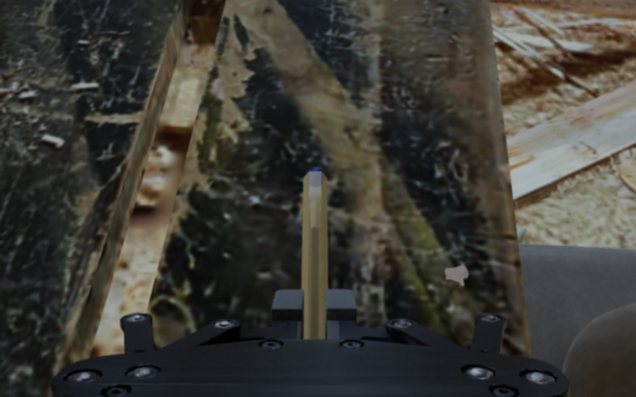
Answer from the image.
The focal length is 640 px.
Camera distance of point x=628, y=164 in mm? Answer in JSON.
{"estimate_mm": 1290}
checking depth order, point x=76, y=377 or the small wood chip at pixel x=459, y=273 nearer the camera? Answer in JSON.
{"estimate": "point x=76, y=377"}
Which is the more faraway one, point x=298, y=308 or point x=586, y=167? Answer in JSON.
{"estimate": "point x=586, y=167"}
